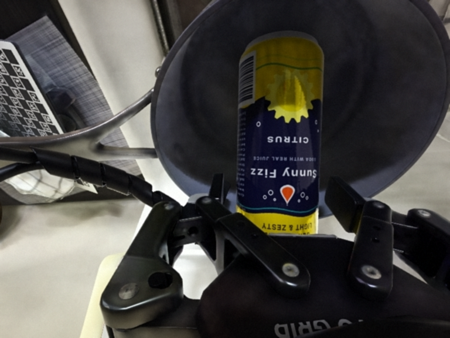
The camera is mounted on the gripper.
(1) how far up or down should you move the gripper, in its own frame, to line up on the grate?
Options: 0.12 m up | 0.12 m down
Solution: 0.12 m up
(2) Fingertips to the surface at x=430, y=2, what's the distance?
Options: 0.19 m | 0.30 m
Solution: 0.19 m
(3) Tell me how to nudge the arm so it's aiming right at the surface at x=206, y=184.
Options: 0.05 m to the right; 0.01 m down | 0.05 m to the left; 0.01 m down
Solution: 0.05 m to the left; 0.01 m down
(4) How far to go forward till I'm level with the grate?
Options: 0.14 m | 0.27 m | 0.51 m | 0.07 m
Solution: 0.07 m
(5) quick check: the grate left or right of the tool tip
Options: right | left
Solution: left
